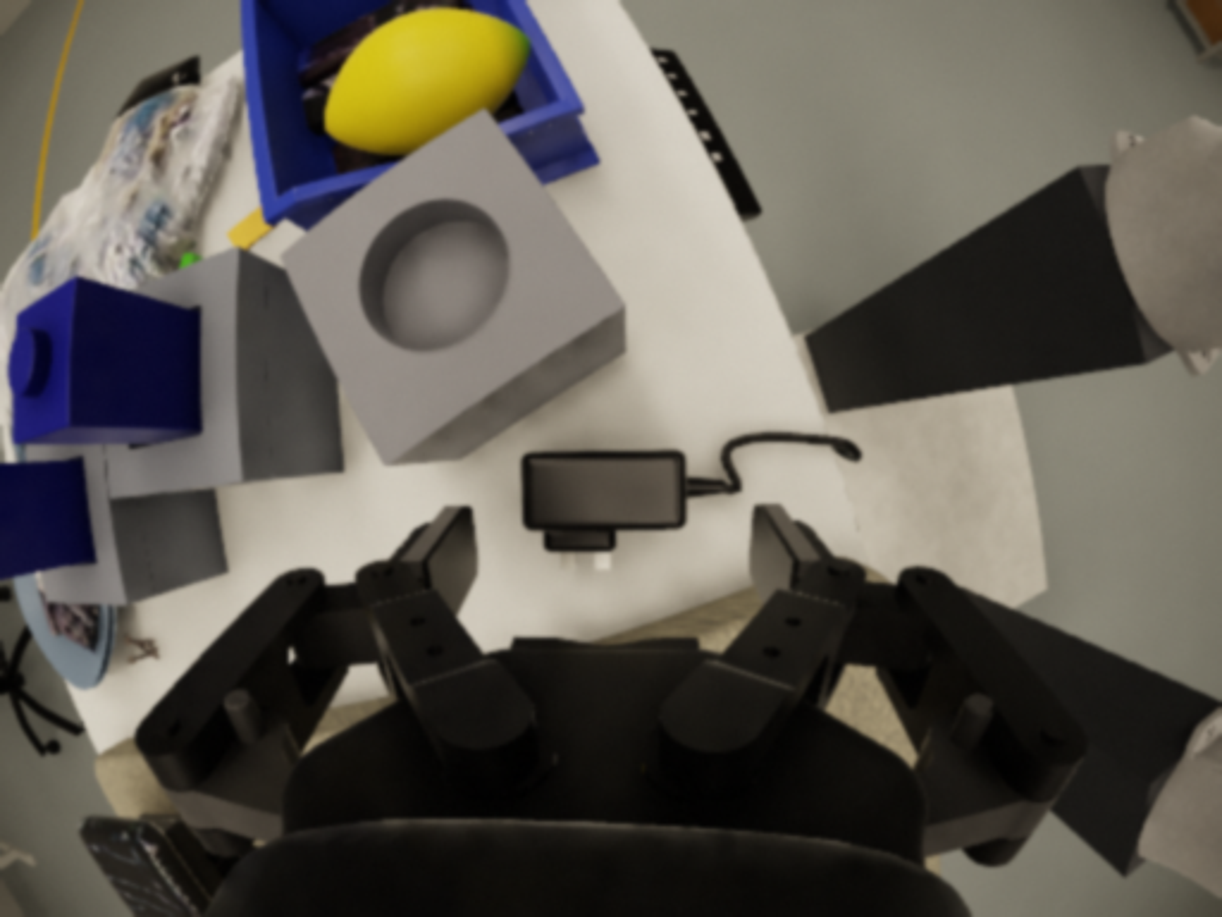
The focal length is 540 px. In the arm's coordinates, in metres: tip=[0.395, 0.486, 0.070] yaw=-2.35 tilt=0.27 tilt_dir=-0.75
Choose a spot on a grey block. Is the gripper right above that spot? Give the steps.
Grey block: pixel (428, 297)
Going straight down, the gripper lands at: (615, 515)
Error right in the image: about -0.067 m
Error up in the image: about 0.079 m
Image right, in the arm's axes = (cos(yaw), sin(yaw)) = (cos(-2.35), sin(-2.35)) = (-0.703, -0.711)
Image up, in the arm's axes = (-sin(yaw), cos(yaw)) = (0.711, -0.703)
Move = error right * image right + error up * image up = -0.067 * (-0.703, -0.711) + 0.079 * (0.711, -0.703) = (0.103, -0.008) m
New position = tip + move = (0.395, 0.486) + (0.103, -0.008) = (0.498, 0.478) m
Length of the move = sqrt(0.103^2 + (-0.008)^2) = 0.103 m
Lined up (within 0.02 m)? 0.103 >= 0.02, so no
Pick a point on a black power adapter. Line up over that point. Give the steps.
Black power adapter: pixel (662, 483)
Going straight down, the gripper lands at: (615, 515)
Error right in the image: about 0.016 m
Error up in the image: about 0.011 m
Image right, in the arm's axes = (cos(yaw), sin(yaw)) = (cos(-2.35), sin(-2.35)) = (-0.703, -0.711)
Image up, in the arm's axes = (-sin(yaw), cos(yaw)) = (0.711, -0.703)
Move = error right * image right + error up * image up = 0.016 * (-0.703, -0.711) + 0.011 * (0.711, -0.703) = (-0.003, -0.019) m
New position = tip + move = (0.395, 0.486) + (-0.003, -0.019) = (0.392, 0.467) m
Length of the move = sqrt((-0.003)^2 + (-0.019)^2) = 0.019 m
Lined up already (within 0.02 m)? 0.019 < 0.02, so yes
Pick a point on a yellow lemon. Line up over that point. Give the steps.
Yellow lemon: pixel (426, 72)
Going straight down, the gripper lands at: (615, 515)
Error right in the image: about -0.071 m
Error up in the image: about 0.170 m
Image right, in the arm's axes = (cos(yaw), sin(yaw)) = (cos(-2.35), sin(-2.35)) = (-0.703, -0.711)
Image up, in the arm's axes = (-sin(yaw), cos(yaw)) = (0.711, -0.703)
Move = error right * image right + error up * image up = -0.071 * (-0.703, -0.711) + 0.170 * (0.711, -0.703) = (0.171, -0.069) m
New position = tip + move = (0.395, 0.486) + (0.171, -0.069) = (0.566, 0.417) m
Length of the move = sqrt(0.171^2 + (-0.069)^2) = 0.184 m
Lined up already (within 0.02 m)? 0.184 >= 0.02, so no
